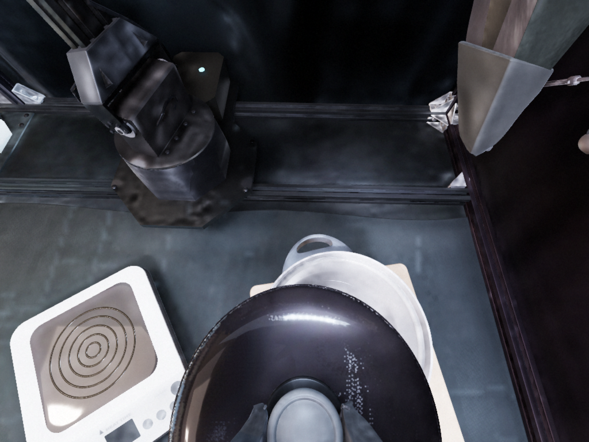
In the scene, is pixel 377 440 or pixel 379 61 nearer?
pixel 377 440

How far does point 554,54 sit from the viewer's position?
0.208ft

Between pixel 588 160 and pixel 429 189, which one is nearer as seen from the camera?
pixel 588 160

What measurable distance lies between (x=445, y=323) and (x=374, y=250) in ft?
0.40

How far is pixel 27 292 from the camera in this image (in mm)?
345

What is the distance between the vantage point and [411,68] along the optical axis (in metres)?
0.41

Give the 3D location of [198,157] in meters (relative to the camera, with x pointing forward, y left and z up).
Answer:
(0.320, 0.116, 0.077)

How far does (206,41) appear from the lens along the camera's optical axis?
42.2cm

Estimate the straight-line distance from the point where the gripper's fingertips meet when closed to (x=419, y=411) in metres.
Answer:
0.05

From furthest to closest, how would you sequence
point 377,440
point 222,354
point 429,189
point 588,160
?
point 429,189 > point 588,160 > point 222,354 > point 377,440

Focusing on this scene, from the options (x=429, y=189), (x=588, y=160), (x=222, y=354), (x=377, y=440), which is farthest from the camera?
(x=429, y=189)

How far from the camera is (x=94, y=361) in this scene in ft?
0.93

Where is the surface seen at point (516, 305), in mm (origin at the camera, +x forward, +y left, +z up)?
(322, -271, -103)

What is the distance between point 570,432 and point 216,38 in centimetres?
65.8

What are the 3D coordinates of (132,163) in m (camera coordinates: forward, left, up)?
(0.308, 0.189, 0.067)

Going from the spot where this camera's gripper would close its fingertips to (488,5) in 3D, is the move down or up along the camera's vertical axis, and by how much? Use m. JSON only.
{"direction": "up", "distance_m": 0.130}

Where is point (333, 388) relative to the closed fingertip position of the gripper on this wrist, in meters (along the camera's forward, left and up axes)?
(0.008, -0.013, 0.002)

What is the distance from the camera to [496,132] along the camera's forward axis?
8.3 cm

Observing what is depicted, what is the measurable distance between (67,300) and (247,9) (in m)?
0.43

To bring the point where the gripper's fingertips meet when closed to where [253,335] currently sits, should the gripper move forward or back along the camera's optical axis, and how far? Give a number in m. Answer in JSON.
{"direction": "forward", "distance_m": 0.018}

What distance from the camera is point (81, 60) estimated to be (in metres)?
0.23

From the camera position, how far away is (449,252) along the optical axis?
0.37m

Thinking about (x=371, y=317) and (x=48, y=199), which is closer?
(x=371, y=317)

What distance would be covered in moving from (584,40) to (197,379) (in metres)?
0.43

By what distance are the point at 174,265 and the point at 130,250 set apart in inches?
2.70

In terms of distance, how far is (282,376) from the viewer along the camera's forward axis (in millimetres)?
112

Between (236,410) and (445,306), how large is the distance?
0.32 metres
